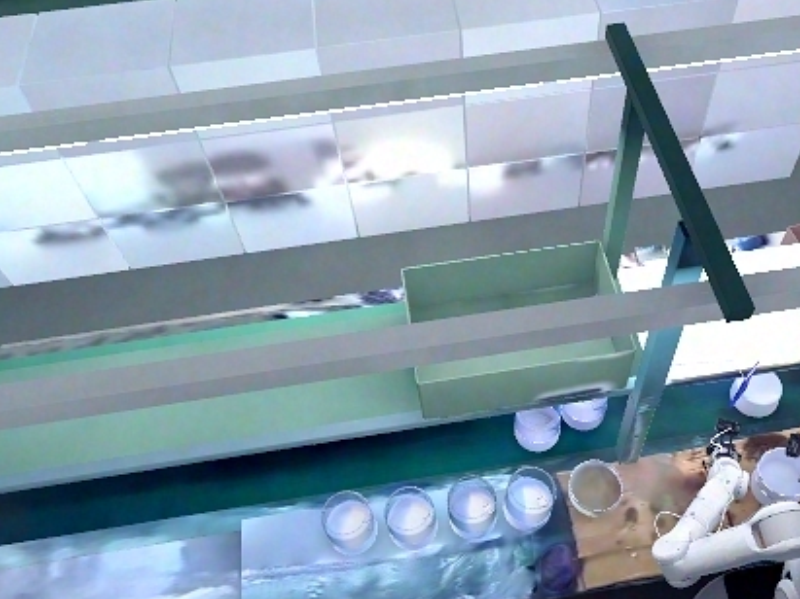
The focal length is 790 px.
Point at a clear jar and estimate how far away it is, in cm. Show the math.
Pixel: (475, 504)
Edges: (472, 474), (472, 538)
Size in the image = 538 − 474 = 64 px
Physical size ≈ 19.2 cm
Depth = focal length × physical size ÷ size in the image = 790 × 19.2 ÷ 64 = 237.0 cm
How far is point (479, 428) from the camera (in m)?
2.710
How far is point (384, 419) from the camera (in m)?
2.261
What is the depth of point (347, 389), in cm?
232.2
